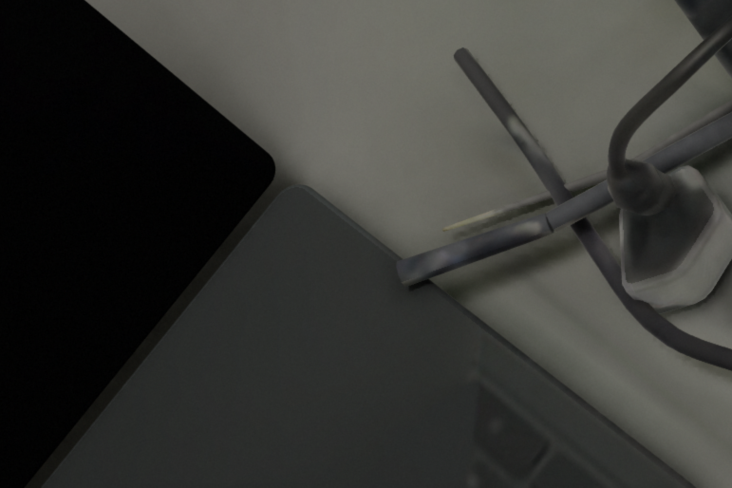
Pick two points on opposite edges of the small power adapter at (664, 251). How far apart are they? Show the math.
Real size ≈ 3.8 cm
Opposite edges: (622, 284), (726, 206)
Size in the image = sqrt((726 - 622)^2 + (284 - 206)^2) = 130 px
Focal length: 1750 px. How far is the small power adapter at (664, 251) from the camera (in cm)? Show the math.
Depth = focal length * real size / size in the image = 1750 * 3.8 / 130 = 51.2 cm
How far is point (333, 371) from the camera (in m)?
0.554
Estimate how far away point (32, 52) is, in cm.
56.6
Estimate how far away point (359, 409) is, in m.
0.541
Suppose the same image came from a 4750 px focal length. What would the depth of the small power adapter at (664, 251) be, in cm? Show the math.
Depth = focal length * real size / size in the image = 4750 * 3.8 / 130 = 138.8 cm
